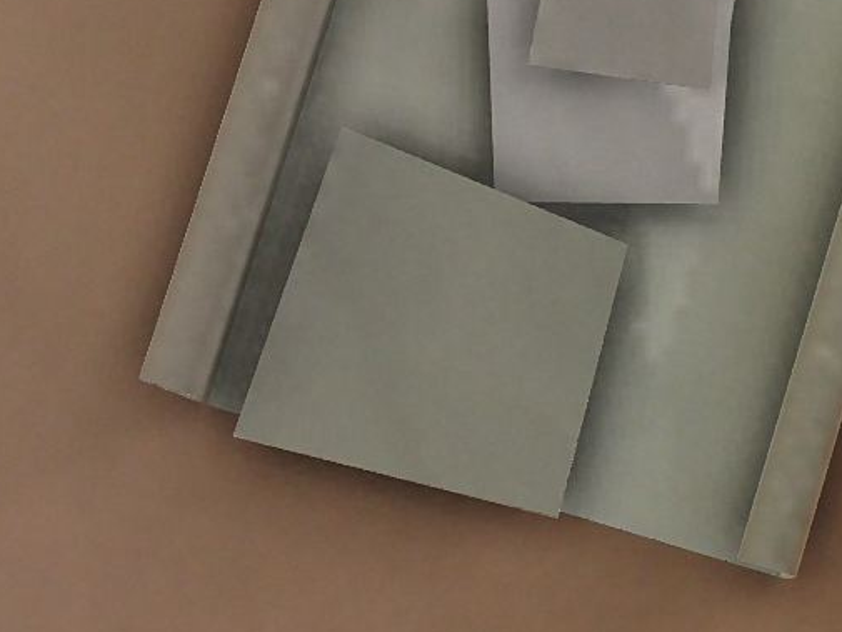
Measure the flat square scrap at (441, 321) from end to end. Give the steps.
Actual size ~ 2.5 cm
Edge pixels: (287, 281), (596, 362)
Size in the image = sqrt((596 - 287)**2 + (362 - 281)**2) = 319 px
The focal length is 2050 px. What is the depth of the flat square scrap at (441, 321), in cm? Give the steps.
Depth = focal length * actual size / size in the image = 2050 * 2.5 / 319 = 16.1 cm
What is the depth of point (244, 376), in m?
0.169
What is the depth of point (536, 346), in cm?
15.8
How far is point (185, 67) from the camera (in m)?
0.173
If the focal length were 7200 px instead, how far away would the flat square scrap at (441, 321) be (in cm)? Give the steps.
Depth = focal length * actual size / size in the image = 7200 * 2.5 / 319 = 56.4 cm
